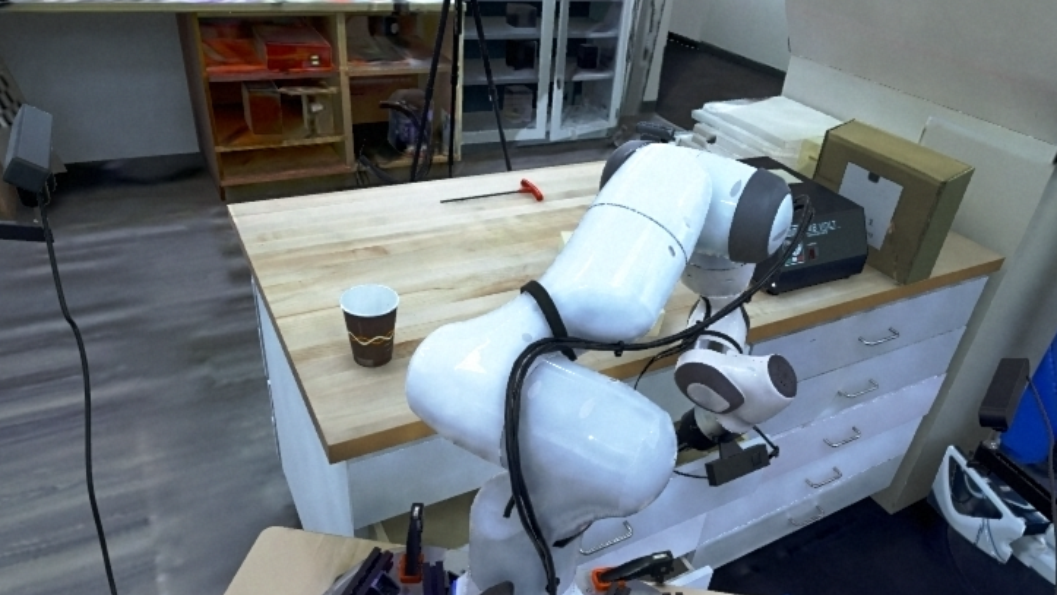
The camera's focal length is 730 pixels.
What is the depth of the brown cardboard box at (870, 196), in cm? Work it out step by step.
Actual size ≈ 31.6 cm
Edges: (814, 173), (948, 229)
Size in pixels = sqrt((948 - 814)^2 + (229 - 173)^2) = 145 px
Distance = focal length * actual size / size in pixels = 730 * 31.6 / 145 = 159.1 cm
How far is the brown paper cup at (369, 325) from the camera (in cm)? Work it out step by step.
Actual size ≈ 12.8 cm
Edges: (369, 285), (369, 366)
Size in pixels = 366 - 285 = 81 px
Distance = focal length * actual size / size in pixels = 730 * 12.8 / 81 = 115.4 cm
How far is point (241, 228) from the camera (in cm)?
148.1
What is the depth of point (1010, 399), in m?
0.96
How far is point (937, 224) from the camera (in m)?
1.50
